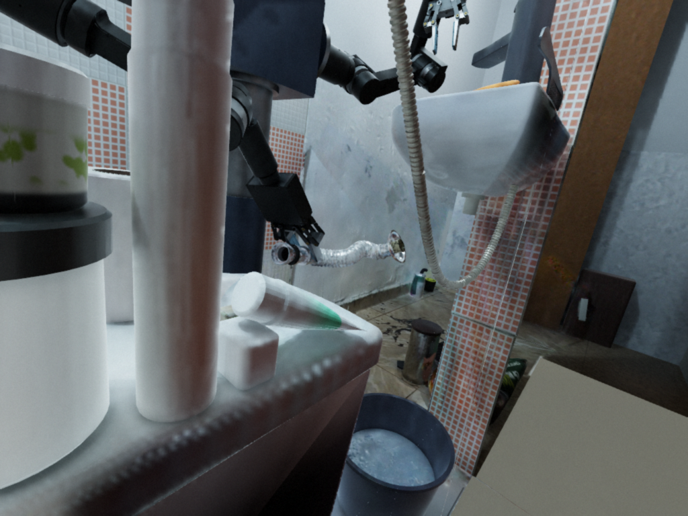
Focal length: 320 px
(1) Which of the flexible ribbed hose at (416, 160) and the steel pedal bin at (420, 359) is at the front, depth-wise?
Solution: the flexible ribbed hose
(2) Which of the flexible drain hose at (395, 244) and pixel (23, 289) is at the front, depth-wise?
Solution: pixel (23, 289)
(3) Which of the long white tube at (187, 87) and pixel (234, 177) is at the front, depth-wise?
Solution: the long white tube at (187, 87)
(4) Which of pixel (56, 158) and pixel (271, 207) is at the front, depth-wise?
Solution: pixel (56, 158)
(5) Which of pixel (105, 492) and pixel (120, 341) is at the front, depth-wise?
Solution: pixel (105, 492)
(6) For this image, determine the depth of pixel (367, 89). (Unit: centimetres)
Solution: 99.3 cm
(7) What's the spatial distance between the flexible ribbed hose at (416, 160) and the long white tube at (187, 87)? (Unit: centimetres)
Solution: 24.0 cm
